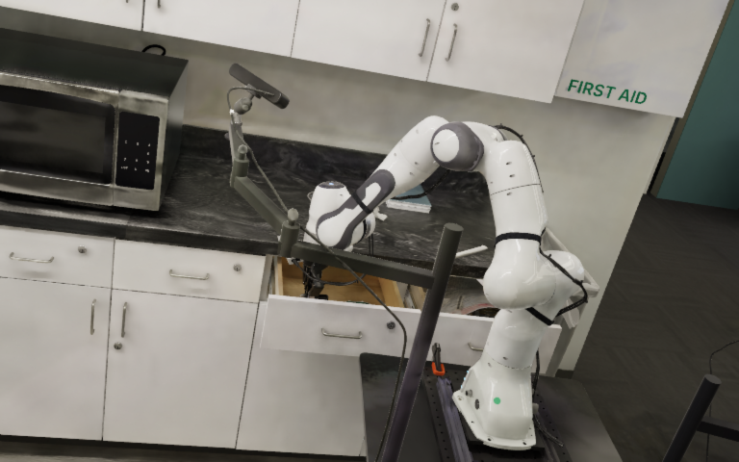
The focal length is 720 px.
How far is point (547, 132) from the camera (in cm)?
263.9
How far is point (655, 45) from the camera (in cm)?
239.0
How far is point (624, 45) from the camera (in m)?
2.375
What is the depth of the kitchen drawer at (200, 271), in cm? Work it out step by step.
Actual span ≈ 40.9 cm
Endpoints: (113, 262), (262, 279)
Span in pixels = √((262 - 113)² + (279 - 262)²) = 150 px
Distance from the camera = focal length × actual span / span in pixels = 720 × 40.9 / 150 = 196.3 cm
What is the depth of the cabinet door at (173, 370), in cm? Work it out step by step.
Actual span ≈ 40.7 cm
Endpoints: (107, 364), (246, 378)
Span in pixels = √((246 - 107)² + (378 - 364)²) = 140 px
Distance from the camera = focal length × actual span / span in pixels = 720 × 40.7 / 140 = 209.3 cm
